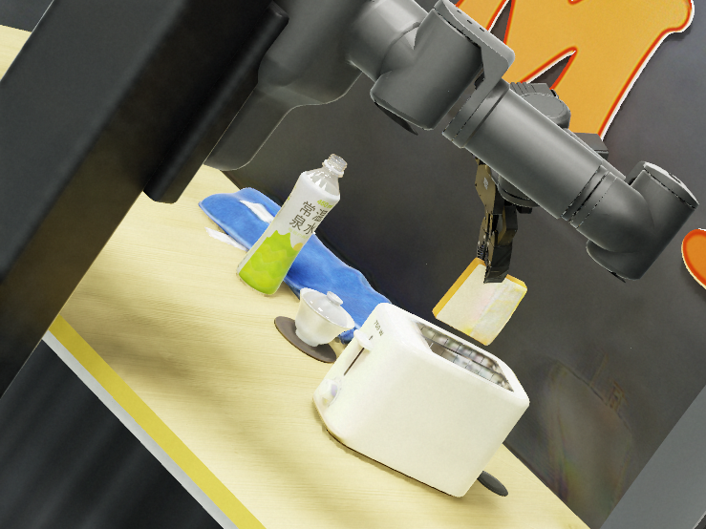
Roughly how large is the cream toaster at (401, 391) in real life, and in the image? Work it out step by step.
Physical size ~ 23.9 cm
Endpoints: (337, 359), (502, 442)
Size in pixels = sqrt((502 - 337)**2 + (442 - 359)**2) = 185 px
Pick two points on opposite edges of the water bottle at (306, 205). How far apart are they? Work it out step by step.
Physical size ~ 21.8 cm
Endpoints: (250, 287), (340, 157)
Size in pixels = sqrt((340 - 250)**2 + (287 - 157)**2) = 158 px
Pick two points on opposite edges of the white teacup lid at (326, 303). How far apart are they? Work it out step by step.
Physical size ~ 6.0 cm
Endpoints: (309, 292), (346, 316)
Size in pixels = sqrt((346 - 309)**2 + (316 - 292)**2) = 44 px
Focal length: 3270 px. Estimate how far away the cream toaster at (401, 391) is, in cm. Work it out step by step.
Depth = focal length * physical size / size in pixels = 3270 * 23.9 / 185 = 422.4 cm
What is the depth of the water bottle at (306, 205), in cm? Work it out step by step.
Depth = focal length * physical size / size in pixels = 3270 * 21.8 / 158 = 451.2 cm
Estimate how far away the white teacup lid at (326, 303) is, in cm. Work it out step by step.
Depth = focal length * physical size / size in pixels = 3270 * 6.0 / 44 = 445.9 cm
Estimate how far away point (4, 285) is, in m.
3.678
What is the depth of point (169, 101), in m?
3.671
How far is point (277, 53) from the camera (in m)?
3.707
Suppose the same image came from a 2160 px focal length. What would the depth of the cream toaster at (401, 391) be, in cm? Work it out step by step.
Depth = focal length * physical size / size in pixels = 2160 * 23.9 / 185 = 279.0 cm
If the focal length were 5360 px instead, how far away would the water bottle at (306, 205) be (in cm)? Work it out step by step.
Depth = focal length * physical size / size in pixels = 5360 * 21.8 / 158 = 739.5 cm
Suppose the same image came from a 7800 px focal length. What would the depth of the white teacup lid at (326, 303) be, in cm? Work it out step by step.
Depth = focal length * physical size / size in pixels = 7800 * 6.0 / 44 = 1063.6 cm
